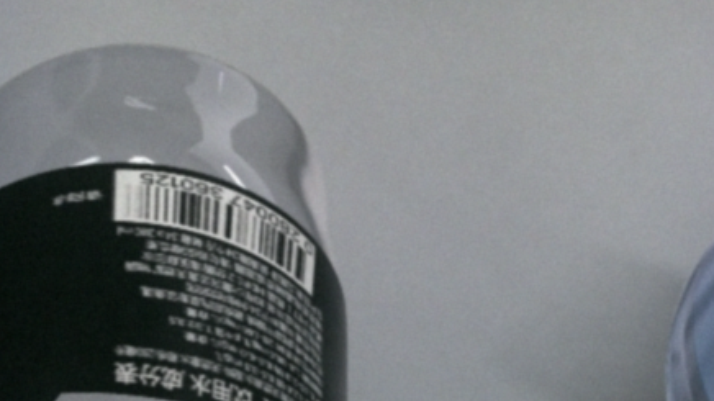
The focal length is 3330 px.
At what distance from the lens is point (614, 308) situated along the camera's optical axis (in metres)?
0.560

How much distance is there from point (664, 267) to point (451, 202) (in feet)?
0.127

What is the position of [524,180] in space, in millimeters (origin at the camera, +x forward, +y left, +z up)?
(588, -30, 3)

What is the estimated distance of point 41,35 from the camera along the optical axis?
606 mm

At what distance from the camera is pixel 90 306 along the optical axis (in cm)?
43.6

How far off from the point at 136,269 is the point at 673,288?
0.151m

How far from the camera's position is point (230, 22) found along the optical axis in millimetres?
618

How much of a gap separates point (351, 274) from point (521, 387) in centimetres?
3.8

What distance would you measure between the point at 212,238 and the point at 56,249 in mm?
21

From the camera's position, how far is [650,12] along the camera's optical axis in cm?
64.1

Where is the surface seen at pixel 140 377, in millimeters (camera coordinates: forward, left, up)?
(428, 28, -23)

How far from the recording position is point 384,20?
0.626m

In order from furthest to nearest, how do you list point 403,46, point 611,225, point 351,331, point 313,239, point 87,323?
1. point 403,46
2. point 611,225
3. point 351,331
4. point 313,239
5. point 87,323

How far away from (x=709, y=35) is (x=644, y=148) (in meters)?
0.044

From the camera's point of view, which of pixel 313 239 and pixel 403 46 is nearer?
pixel 313 239

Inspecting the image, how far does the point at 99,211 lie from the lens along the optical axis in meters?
0.448

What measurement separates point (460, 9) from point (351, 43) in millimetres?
27

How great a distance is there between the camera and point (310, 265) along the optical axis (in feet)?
1.511

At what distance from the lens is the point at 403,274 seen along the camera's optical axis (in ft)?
1.838

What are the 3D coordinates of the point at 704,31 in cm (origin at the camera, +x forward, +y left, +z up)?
(63.8, -6.7, 3.2)

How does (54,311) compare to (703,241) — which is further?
(703,241)

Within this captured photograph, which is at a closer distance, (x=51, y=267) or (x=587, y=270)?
(x=51, y=267)

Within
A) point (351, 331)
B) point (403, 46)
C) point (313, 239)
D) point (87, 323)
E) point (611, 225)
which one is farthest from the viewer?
point (403, 46)
